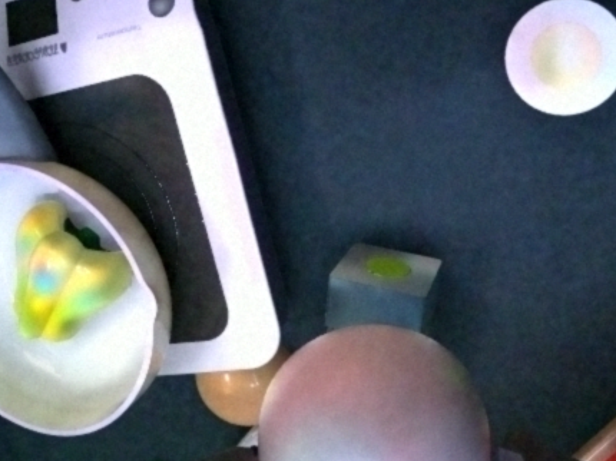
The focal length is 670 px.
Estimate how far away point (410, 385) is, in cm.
10.2
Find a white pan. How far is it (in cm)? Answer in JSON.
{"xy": [118, 347], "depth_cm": 29.4}
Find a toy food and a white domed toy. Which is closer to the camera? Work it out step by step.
Toy food: pixel (75, 281), depth ≈ 26.6 cm
White domed toy: pixel (579, 50), depth ≈ 22.4 cm
Comparison: 22.4 < 26.6
Closer: white domed toy
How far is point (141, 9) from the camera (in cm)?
25.8
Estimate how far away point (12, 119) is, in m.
0.26
